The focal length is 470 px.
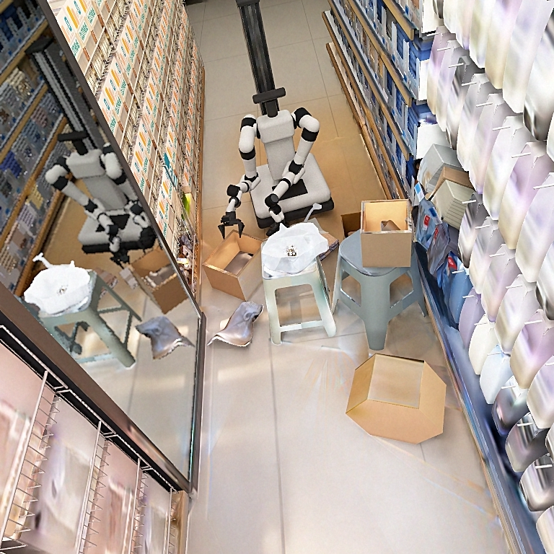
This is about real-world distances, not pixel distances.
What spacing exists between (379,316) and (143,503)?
1.217 metres

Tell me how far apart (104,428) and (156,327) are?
1.609 ft

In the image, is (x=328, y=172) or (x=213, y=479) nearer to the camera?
(x=213, y=479)

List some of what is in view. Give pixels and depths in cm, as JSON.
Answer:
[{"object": "silvery grey bag", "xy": [248, 312], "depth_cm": 251.6}, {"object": "light brown box", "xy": [380, 388], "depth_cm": 179.2}, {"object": "light green plastic stool", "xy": [318, 280], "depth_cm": 212.2}, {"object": "grey blue plastic stool", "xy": [349, 262], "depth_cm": 205.7}]

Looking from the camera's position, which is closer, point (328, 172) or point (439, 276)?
point (439, 276)

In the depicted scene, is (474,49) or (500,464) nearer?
(474,49)

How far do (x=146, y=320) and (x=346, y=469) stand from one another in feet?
3.330

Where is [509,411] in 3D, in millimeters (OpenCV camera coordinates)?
(765, 442, 1545)

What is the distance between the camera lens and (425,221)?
7.387 feet

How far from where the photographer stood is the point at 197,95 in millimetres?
3893

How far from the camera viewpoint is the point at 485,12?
1.218m

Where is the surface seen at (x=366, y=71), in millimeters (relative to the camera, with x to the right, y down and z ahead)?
(521, -1194, 2724)

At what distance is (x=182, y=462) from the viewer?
190.2cm

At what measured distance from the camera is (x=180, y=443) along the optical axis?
1.913 meters

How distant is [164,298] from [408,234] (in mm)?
1045

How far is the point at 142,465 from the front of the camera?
1.684 metres

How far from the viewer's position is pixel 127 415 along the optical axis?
148.5 cm

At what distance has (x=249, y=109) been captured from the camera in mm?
4057
